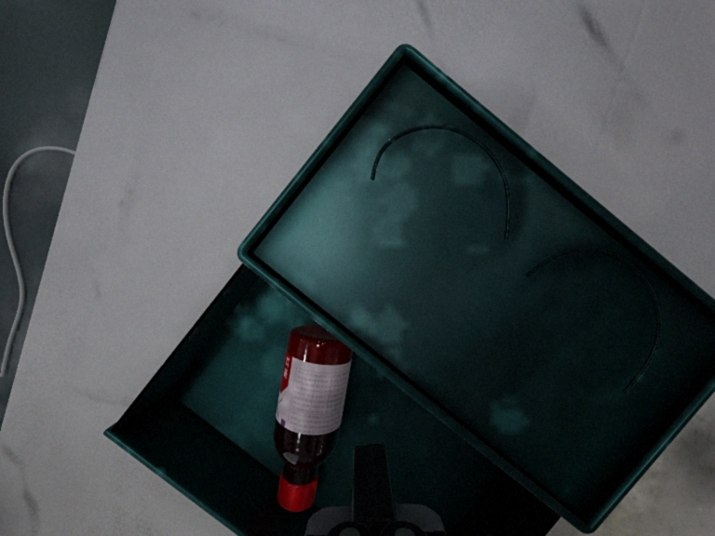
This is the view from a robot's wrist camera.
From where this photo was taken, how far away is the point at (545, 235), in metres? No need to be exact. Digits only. 0.18
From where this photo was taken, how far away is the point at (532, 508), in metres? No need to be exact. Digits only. 0.21
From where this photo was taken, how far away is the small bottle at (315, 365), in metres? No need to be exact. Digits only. 0.20
